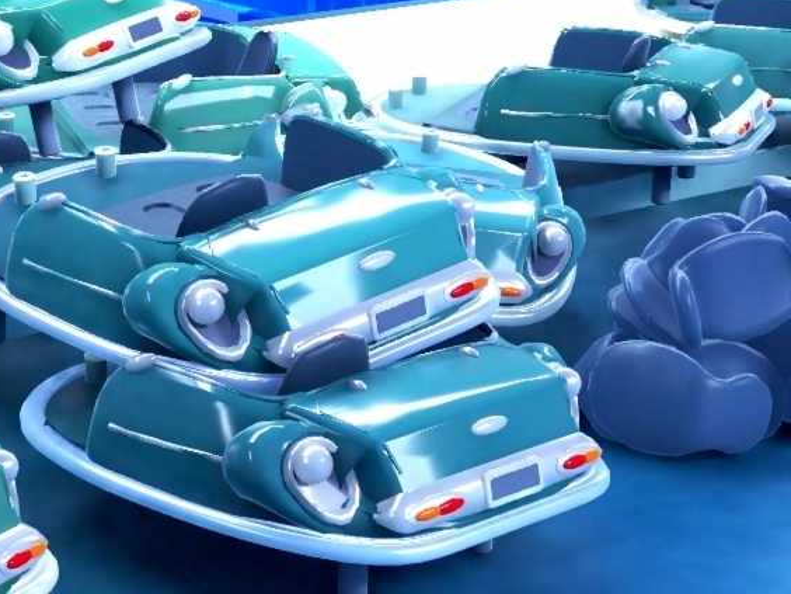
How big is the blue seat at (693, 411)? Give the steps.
True size ~ 6.4 cm
Edges: (590, 377), (762, 434)
Size in pixels = sqrt((762 - 590)**2 + (434 - 377)**2) = 181 px
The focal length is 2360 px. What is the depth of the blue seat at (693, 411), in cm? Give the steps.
Depth = focal length * true size / size in pixels = 2360 * 6.4 / 181 = 83.4 cm
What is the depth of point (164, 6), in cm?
96.2
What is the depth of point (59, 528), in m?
0.77
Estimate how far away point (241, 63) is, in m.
1.12
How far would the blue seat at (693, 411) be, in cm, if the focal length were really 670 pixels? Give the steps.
Depth = focal length * true size / size in pixels = 670 * 6.4 / 181 = 23.7 cm
